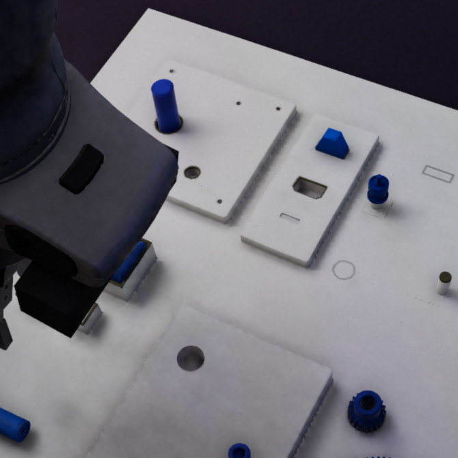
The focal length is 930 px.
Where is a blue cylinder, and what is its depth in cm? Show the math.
Location: (169, 108)
Edges: (155, 108), (176, 103)
Apparent span = √((176 - 155)² + (108 - 103)²) = 22 px
True span ≈ 1.6 cm
Distance = focal length × true span / apparent span = 930 × 1.6 / 22 = 67.6 cm
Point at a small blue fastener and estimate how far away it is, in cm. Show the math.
Location: (240, 456)
Edges: (227, 456), (250, 456)
Apparent span = 250 - 227 = 23 px
True span ≈ 1.3 cm
Distance = focal length × true span / apparent span = 930 × 1.3 / 23 = 52.6 cm
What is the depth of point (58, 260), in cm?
36.2
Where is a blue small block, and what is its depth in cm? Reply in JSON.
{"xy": [339, 149], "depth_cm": 64.0}
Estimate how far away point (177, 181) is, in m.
0.652
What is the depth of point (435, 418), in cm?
55.2
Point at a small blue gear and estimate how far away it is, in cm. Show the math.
Location: (373, 407)
Edges: (347, 411), (385, 411)
Apparent span = 385 - 347 = 38 px
True span ≈ 2.2 cm
Distance = focal length × true span / apparent span = 930 × 2.2 / 38 = 53.8 cm
